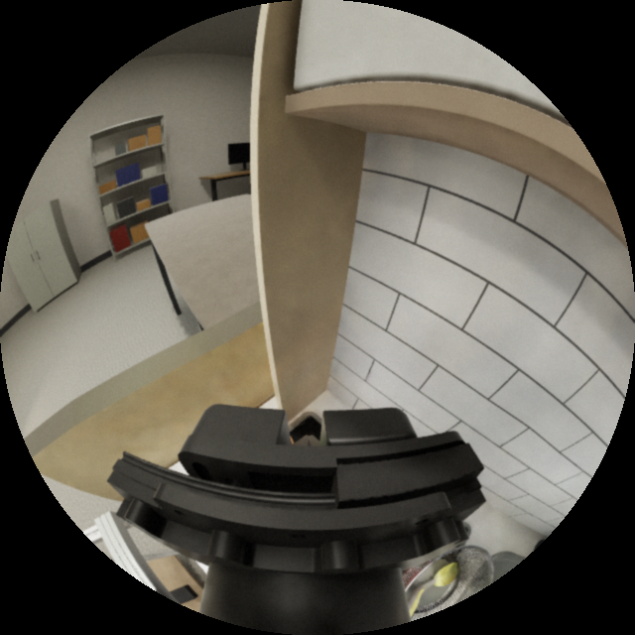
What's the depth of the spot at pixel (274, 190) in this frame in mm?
85 mm.
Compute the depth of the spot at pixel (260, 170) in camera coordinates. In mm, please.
74 mm.
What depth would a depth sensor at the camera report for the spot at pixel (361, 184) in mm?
122 mm.
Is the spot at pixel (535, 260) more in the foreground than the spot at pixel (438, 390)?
Yes.
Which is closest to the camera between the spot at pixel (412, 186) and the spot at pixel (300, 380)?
The spot at pixel (412, 186).
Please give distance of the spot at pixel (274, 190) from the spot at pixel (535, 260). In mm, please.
132 mm.
